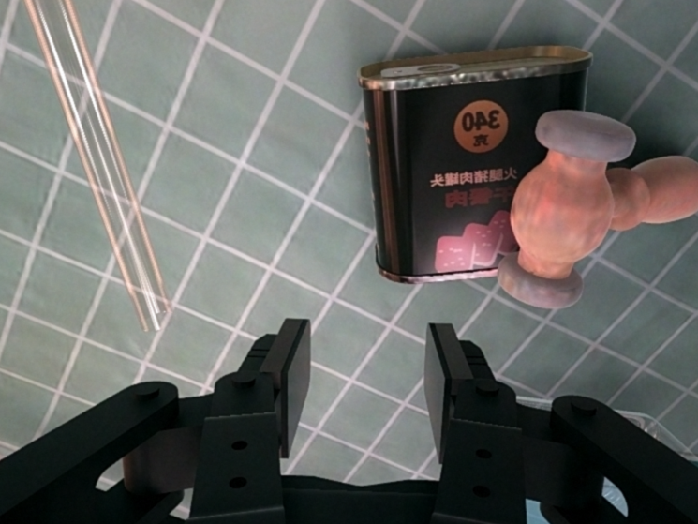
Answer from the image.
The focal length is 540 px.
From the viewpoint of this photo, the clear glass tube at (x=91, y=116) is 25.0 cm away.
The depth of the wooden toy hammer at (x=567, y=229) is 19.5 cm.
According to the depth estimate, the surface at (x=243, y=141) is 27.3 cm from the camera.
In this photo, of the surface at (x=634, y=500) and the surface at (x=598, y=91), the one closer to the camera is the surface at (x=634, y=500).
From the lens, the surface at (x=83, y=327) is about 32.7 cm away.
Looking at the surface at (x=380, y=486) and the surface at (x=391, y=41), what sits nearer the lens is the surface at (x=380, y=486).
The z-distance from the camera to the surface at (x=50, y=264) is 30.7 cm.
